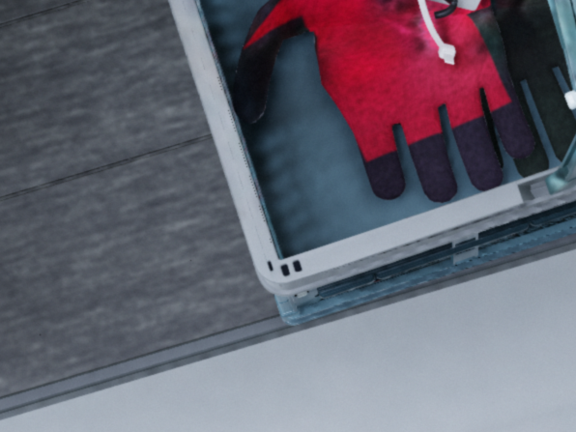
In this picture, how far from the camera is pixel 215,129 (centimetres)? 124
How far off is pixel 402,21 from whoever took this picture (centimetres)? 138
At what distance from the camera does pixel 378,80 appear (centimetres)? 137
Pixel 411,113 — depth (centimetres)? 137
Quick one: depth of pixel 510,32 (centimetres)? 138
